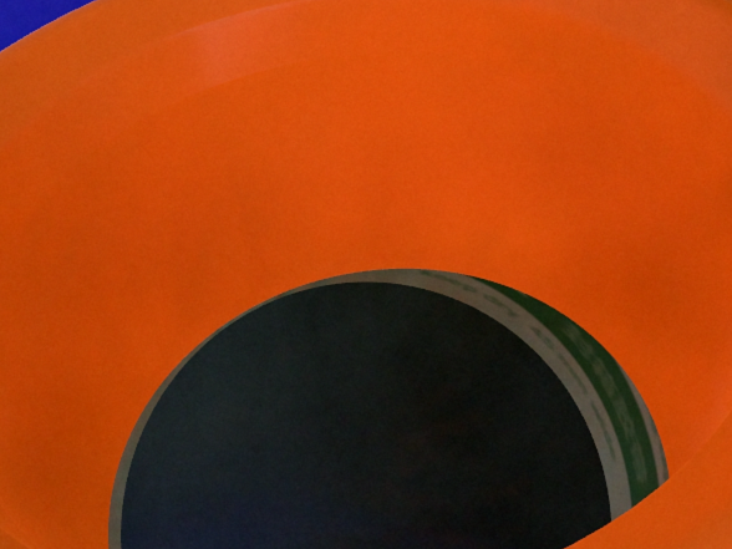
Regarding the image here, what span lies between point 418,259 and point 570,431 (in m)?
0.086

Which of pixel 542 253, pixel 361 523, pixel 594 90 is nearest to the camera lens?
pixel 594 90

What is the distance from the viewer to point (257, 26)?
0.096m

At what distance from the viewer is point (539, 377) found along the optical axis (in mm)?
201

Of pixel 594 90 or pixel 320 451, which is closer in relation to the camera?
pixel 594 90

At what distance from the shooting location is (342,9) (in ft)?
0.315

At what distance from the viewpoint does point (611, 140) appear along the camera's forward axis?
90 millimetres

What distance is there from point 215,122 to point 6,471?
4.6cm

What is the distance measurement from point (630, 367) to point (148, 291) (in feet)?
0.193

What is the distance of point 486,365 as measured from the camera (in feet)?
0.669

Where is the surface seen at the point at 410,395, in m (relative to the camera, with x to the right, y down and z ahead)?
(0.010, 0.027, 0.197)

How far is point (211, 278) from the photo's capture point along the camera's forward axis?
113mm

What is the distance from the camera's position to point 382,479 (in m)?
0.179

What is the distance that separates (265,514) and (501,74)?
110 millimetres

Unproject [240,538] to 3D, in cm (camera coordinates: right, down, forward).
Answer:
(-2.4, 5.1, 16.9)

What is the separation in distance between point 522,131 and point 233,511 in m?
0.108

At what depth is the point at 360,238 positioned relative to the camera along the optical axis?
0.119 m

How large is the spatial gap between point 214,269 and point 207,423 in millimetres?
86

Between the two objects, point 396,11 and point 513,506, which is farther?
point 513,506

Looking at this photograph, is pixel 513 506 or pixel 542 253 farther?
pixel 513 506

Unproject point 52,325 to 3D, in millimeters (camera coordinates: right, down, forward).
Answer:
(-33, 5, 91)

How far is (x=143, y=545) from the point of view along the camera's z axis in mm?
168

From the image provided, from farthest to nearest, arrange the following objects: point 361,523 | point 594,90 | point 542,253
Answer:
point 361,523 > point 542,253 > point 594,90
